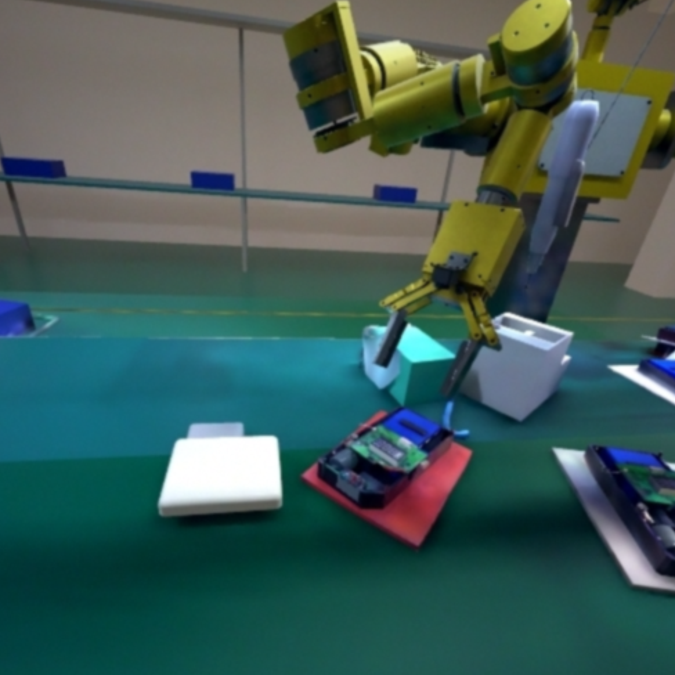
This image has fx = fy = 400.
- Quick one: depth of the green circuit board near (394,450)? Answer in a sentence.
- The camera sees the green circuit board near (394,450) at a depth of 499 mm.
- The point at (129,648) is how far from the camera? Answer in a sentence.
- The camera sees the point at (129,648) at a depth of 313 mm.
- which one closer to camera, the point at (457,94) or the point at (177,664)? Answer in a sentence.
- For the point at (457,94) versus the point at (177,664), closer to the camera is the point at (177,664).
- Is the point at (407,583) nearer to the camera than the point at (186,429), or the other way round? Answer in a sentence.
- Comparing the point at (186,429) with the point at (407,583), the nearer to the camera is the point at (407,583).
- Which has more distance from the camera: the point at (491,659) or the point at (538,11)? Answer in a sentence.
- Depth comparison of the point at (538,11) and the point at (491,659): the farther is the point at (538,11).
